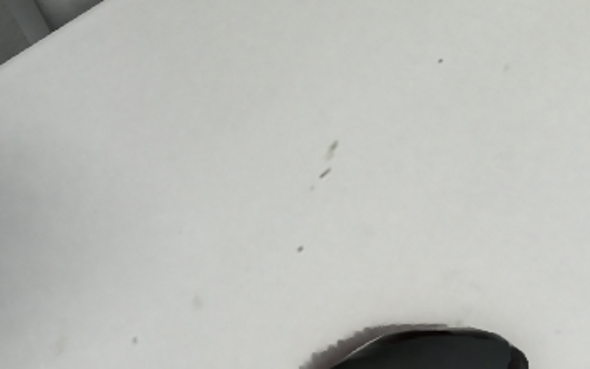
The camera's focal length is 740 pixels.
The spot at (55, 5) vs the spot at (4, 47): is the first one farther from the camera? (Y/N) N
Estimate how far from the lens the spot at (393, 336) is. 22.4 cm
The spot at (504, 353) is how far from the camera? 22.0 cm
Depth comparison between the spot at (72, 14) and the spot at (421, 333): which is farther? The spot at (72, 14)
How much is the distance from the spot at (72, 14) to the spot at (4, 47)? 39.6 cm
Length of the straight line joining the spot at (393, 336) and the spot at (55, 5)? 29.7 cm
